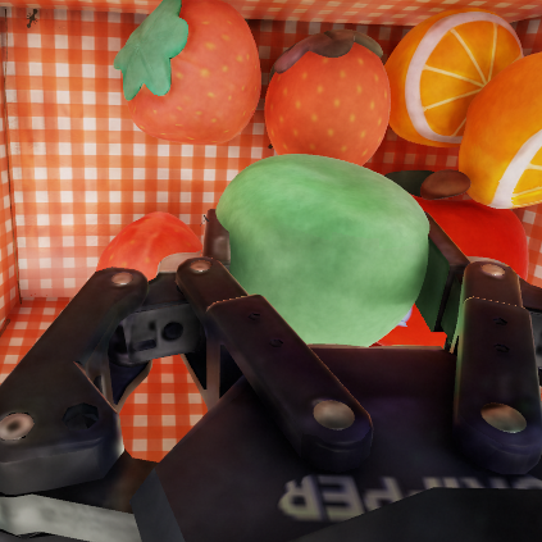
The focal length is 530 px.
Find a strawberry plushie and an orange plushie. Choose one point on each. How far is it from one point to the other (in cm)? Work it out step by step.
Strawberry plushie: pixel (200, 77), depth ≈ 18.1 cm
Orange plushie: pixel (509, 162), depth ≈ 18.0 cm
Difference in the image plane ≈ 10.9 cm
Depth difference = 18.1 − 18.0 = 0.1 cm
Distance = √(difference in the image plane² + depth difference²) = √(10.9² + 0.1²) = 10.9 cm
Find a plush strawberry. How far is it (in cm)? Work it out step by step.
Location: (329, 80)
Edges: (269, 85), (390, 102)
Size in the image = √((390 − 269)² + (102 − 85)²) = 122 px
Real size ≈ 4.7 cm
Distance from the camera = focal length × real size / size in the image = 530 × 4.7 / 122 = 20.4 cm
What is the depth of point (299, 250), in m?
0.137
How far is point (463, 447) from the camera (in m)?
0.079
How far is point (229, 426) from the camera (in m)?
0.086
